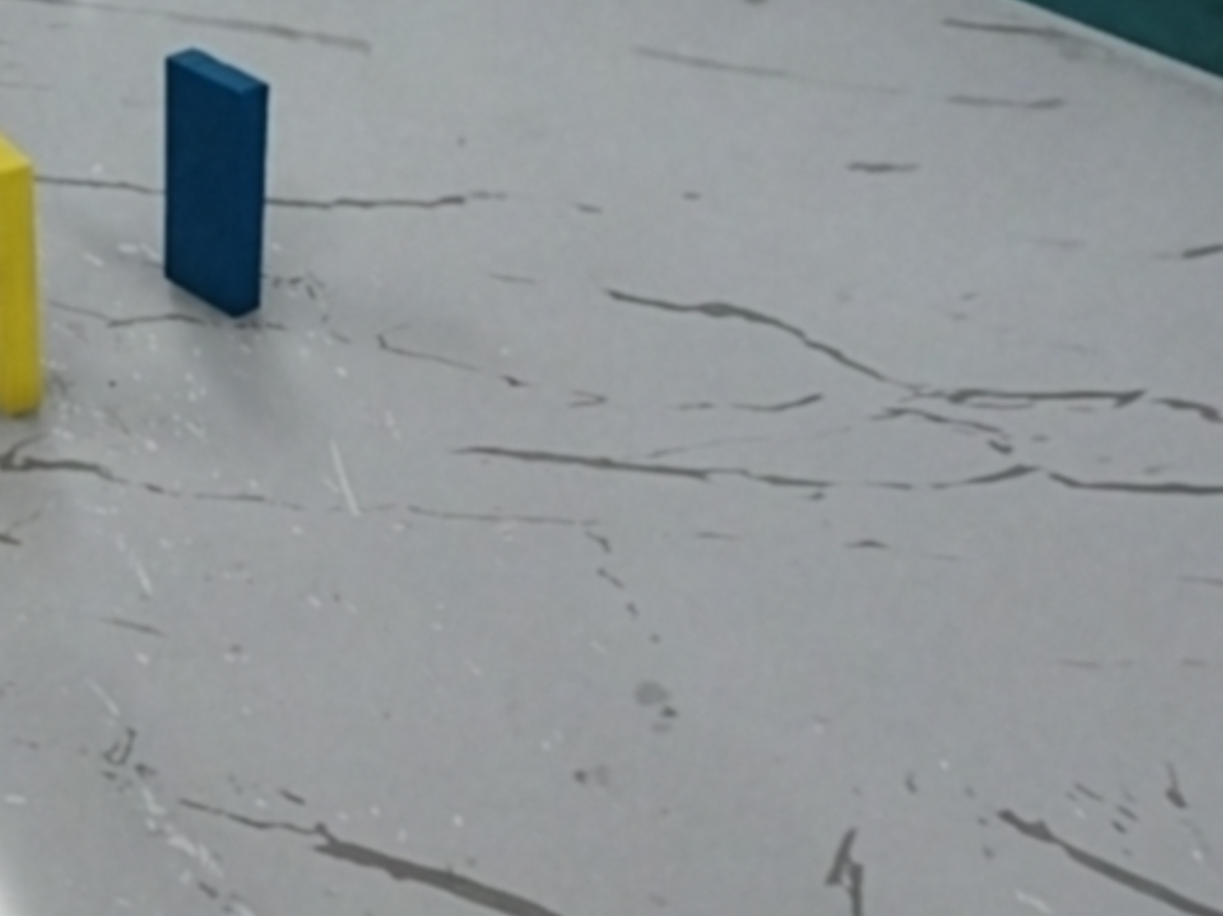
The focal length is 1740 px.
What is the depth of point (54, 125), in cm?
36.9
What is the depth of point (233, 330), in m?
0.306
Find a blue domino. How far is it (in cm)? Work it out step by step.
Pixel: (220, 203)
Edges: (217, 58), (217, 307)
Size in the image = 307 − 58 = 249 px
True size ≈ 4.4 cm
Depth = focal length × true size ÷ size in the image = 1740 × 4.4 ÷ 249 = 30.7 cm
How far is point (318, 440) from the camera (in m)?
0.280
